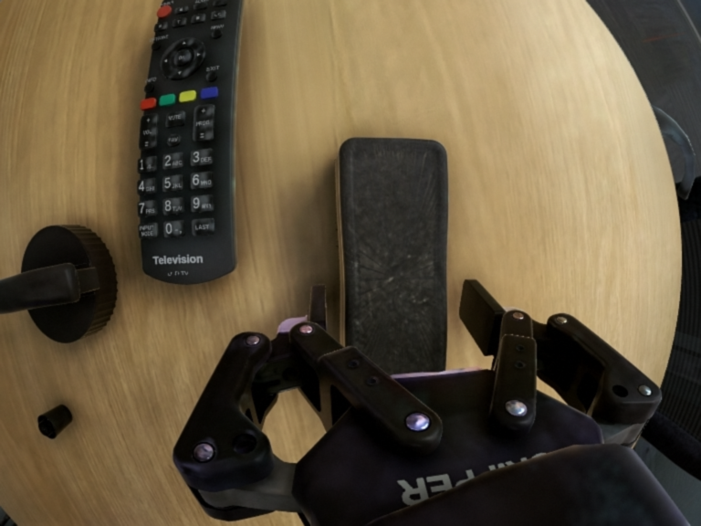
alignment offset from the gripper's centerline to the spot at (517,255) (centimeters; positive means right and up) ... (7.5, 1.5)
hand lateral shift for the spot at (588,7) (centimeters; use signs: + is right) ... 17.4
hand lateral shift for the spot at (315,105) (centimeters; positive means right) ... -3.8
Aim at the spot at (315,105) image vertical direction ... up
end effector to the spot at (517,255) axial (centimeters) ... 1.1
